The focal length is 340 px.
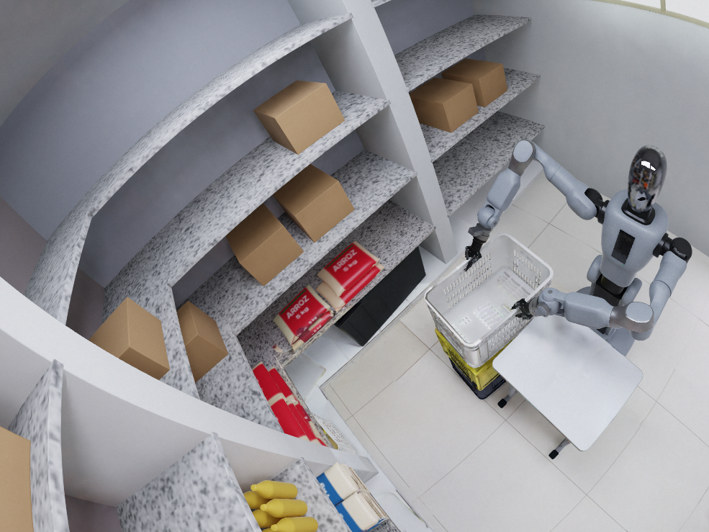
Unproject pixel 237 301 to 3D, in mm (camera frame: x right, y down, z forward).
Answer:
(-717, 216, 1959)

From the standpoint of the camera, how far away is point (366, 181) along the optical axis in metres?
2.145

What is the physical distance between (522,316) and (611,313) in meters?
0.445

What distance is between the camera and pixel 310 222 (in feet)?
6.199

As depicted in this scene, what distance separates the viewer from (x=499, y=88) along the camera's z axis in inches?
84.40

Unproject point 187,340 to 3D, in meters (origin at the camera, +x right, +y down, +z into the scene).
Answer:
(-0.860, 0.387, 1.553)

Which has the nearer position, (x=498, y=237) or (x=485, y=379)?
(x=498, y=237)

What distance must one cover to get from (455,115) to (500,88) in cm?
54.6

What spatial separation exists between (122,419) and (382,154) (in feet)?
6.890

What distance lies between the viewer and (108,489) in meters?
0.724

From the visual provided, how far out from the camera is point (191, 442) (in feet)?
2.698

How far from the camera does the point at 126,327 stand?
101.1 centimetres

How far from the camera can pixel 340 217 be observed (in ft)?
6.527

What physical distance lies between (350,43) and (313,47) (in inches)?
17.94

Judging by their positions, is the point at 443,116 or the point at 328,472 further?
the point at 443,116

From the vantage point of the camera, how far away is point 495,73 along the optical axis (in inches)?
80.40

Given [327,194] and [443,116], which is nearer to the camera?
[327,194]

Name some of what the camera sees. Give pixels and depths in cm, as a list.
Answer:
- empty white crate [489, 300]: 170.6 cm
- red bag [304, 338]: 217.8 cm
